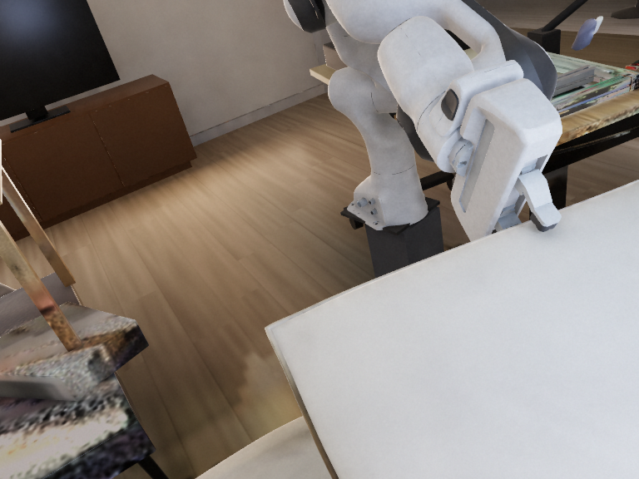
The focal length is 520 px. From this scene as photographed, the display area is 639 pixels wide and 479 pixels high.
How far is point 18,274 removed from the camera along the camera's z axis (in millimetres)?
1223

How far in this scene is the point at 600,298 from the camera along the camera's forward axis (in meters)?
0.401

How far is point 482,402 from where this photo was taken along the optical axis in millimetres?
362

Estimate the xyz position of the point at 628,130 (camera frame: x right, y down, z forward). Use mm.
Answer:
(780, -276, 1311)

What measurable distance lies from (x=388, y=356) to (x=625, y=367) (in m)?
0.165

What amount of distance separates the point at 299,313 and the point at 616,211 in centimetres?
30.2

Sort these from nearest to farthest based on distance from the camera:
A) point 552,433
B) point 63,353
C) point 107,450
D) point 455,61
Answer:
point 552,433, point 455,61, point 107,450, point 63,353

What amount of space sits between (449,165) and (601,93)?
3.308ft

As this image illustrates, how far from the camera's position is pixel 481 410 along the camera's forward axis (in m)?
0.359

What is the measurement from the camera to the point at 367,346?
1.347 ft

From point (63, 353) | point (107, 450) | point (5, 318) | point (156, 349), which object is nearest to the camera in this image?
point (107, 450)

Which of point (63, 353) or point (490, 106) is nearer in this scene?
point (490, 106)

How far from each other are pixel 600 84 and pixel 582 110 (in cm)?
8.7

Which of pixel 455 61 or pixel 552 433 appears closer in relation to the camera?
pixel 552 433

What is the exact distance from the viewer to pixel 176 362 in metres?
2.011

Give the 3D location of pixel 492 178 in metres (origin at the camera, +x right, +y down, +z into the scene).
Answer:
(0.162, -0.057, 0.486)

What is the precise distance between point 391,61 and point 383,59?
0.020 metres

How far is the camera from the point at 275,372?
1.854 meters

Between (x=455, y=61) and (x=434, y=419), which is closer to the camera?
(x=434, y=419)

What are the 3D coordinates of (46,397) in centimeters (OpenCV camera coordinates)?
(-71.1, 41.0, 135.2)

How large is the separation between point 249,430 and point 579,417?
146.4 cm

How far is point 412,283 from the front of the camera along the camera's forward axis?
1.466ft

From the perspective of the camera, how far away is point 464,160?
1.699 ft
